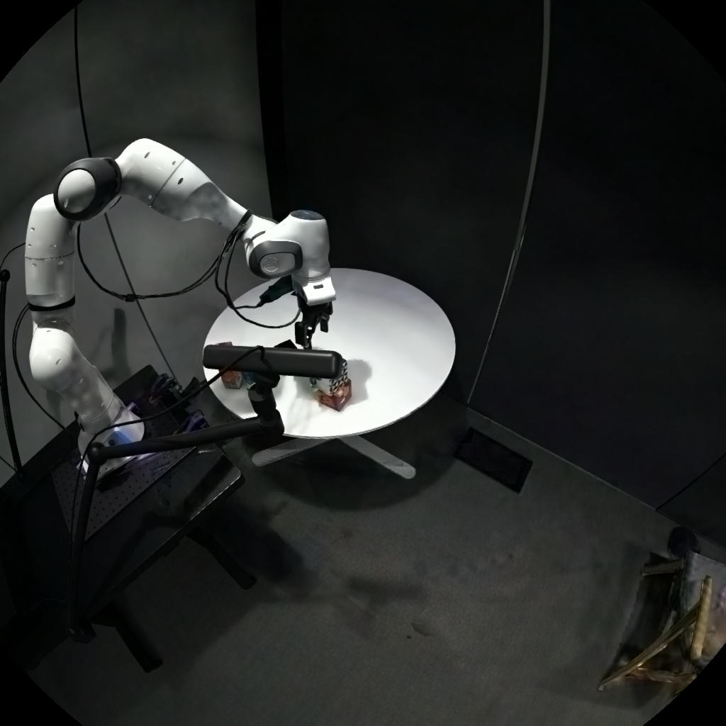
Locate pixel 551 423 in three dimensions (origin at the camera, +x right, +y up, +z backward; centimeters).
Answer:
(102.5, -33.0, -149.0)

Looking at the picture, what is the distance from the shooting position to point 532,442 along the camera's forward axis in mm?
1646

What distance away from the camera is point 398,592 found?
3.642 ft

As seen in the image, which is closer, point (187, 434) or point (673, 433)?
point (187, 434)

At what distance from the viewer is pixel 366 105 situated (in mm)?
1123

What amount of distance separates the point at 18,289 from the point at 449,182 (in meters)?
1.95

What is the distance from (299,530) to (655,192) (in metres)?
2.00

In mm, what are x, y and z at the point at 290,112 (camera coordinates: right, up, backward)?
(-414, 1429, -1371)

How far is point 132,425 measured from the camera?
64.2cm

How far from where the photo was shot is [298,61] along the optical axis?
43.89 inches

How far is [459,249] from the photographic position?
4.327 ft

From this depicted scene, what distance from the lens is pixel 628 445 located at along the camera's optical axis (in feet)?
3.95

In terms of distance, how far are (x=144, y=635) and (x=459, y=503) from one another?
5.575ft

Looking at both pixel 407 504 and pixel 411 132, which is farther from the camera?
pixel 407 504

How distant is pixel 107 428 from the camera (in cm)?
38.7

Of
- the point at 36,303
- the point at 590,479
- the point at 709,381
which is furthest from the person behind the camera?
the point at 590,479

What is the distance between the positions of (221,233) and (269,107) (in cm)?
81.2
